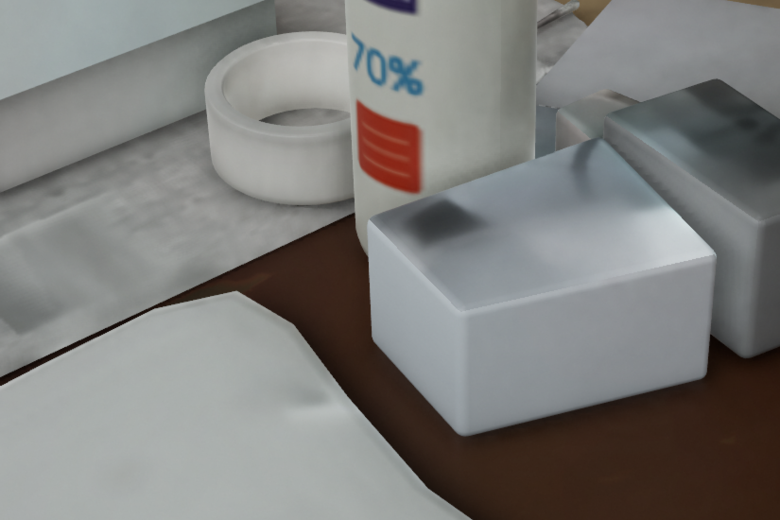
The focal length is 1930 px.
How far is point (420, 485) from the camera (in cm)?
48.3
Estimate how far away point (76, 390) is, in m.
0.51
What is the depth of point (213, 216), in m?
0.59
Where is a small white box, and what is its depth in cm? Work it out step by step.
Location: (475, 286)
Edge pixels: (371, 326), (707, 244)
Size in the image = sqrt((707 - 371)^2 + (326 - 244)^2) = 346 px
Real size ≈ 9.7 cm
Depth = focal length * real size / size in the image = 1930 * 9.7 / 346 = 54.1 cm
